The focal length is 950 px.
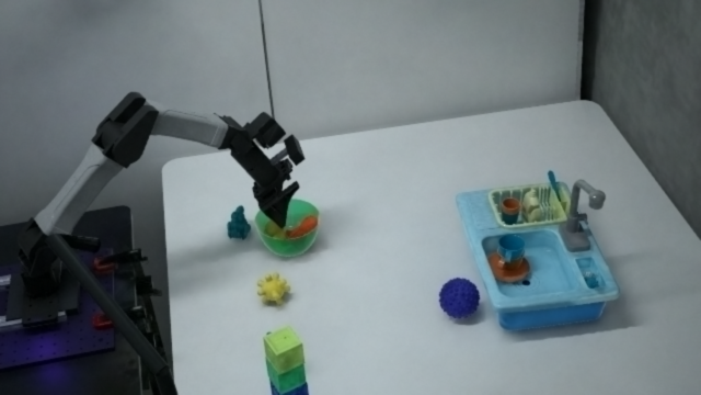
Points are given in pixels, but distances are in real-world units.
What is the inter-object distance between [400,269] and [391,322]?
0.554ft

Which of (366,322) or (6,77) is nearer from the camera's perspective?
(366,322)

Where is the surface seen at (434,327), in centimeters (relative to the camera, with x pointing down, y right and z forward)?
(27.6, 17.8, 201.0)

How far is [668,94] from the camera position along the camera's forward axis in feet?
7.36

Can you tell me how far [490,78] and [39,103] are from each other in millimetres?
1187

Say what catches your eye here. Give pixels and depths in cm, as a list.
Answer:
- grey toy faucet [569,233]: 205.8 cm
- yellow green block [279,351]: 168.6 cm
- purple blue ball [451,295]: 198.2 cm
- blue toy sink [559,264]: 208.3 cm
- light yellow basket [553,209]: 216.5 cm

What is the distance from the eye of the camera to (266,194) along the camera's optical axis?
2116 mm

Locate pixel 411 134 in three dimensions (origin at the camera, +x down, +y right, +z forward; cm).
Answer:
(-17.3, 16.7, 259.3)

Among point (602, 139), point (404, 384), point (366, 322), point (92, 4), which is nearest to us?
point (404, 384)

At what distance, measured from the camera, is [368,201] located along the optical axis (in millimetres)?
2366

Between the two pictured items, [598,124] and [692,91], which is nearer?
[692,91]

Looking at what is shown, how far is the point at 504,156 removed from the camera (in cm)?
249.1

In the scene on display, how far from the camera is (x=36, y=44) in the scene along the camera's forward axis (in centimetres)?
228.8

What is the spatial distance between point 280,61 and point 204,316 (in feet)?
2.39

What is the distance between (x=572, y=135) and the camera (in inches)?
100.47

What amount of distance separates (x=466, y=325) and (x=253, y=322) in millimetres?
457

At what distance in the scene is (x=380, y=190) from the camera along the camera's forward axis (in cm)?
239.9

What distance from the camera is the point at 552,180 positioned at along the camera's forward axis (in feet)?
7.22
